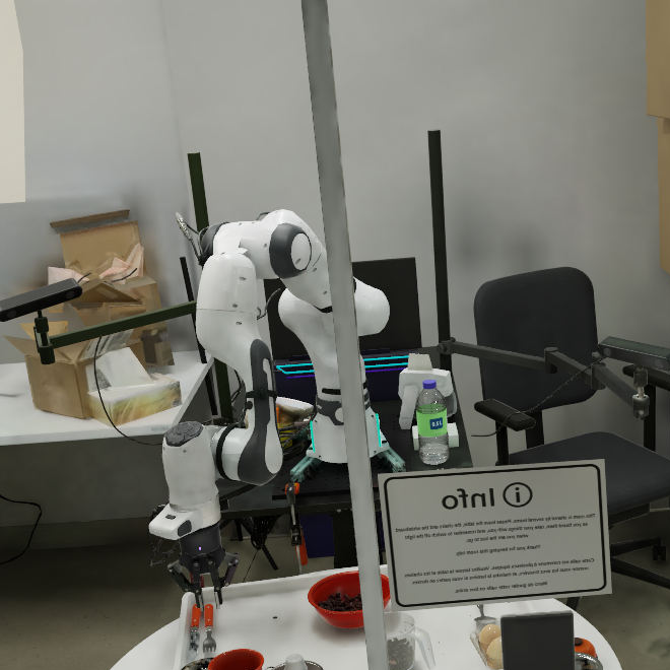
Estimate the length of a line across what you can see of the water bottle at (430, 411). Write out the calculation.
Physical size ≈ 19.4 cm
Opposite edges: (429, 379), (434, 464)
Apparent size = √((434 − 429)² + (464 − 379)²) = 85 px
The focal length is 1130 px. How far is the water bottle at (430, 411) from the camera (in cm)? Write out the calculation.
Depth = focal length × physical size ÷ apparent size = 1130 × 19.4 ÷ 85 = 257.9 cm
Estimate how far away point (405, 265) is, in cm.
290.1
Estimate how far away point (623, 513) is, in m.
3.301
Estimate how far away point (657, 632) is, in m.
3.361
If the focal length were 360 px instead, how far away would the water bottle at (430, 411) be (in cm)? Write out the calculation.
Depth = focal length × physical size ÷ apparent size = 360 × 19.4 ÷ 85 = 82.2 cm
